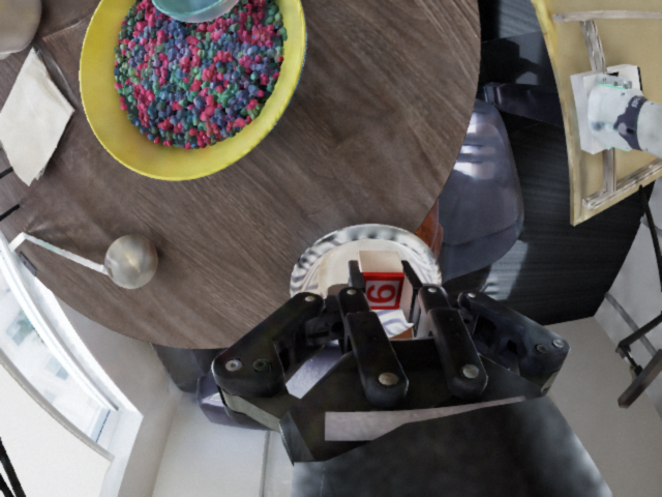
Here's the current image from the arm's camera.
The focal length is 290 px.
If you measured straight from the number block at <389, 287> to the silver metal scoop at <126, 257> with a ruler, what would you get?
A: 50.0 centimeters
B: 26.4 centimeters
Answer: B
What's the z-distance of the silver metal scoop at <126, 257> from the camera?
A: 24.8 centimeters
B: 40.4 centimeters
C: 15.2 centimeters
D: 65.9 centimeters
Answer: A
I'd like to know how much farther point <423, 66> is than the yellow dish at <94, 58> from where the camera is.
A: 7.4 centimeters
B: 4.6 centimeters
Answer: A
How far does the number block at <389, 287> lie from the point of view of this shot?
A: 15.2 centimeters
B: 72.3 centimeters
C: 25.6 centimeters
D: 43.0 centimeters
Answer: A
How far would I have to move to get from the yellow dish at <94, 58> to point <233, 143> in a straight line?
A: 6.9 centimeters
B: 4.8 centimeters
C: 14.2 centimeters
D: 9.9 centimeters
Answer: C
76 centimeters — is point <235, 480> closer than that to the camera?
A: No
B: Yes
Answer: A
